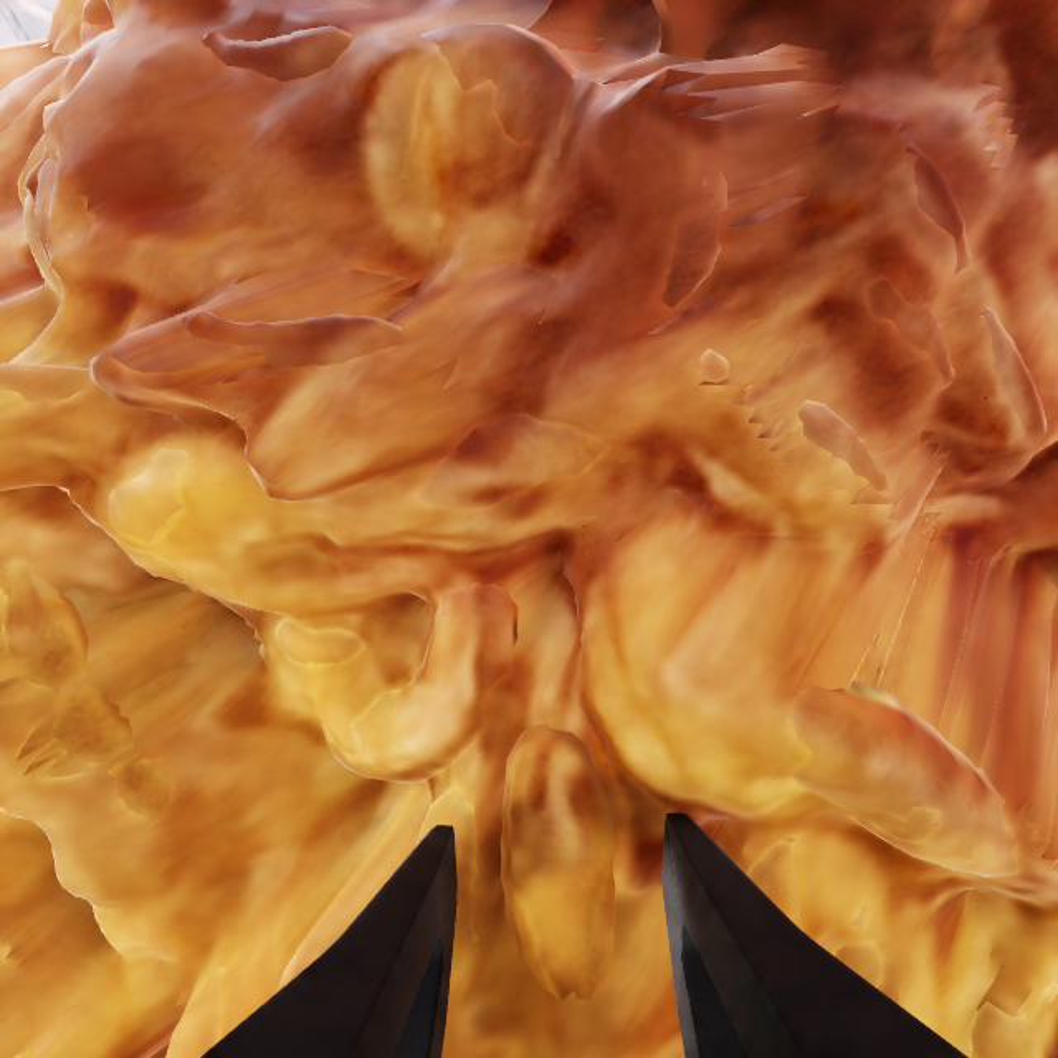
Question: Hey, how wide's the orange food at (548, 863), in centimetres? No need to be exact. Say it as you would aloud.
Answer: two centimetres

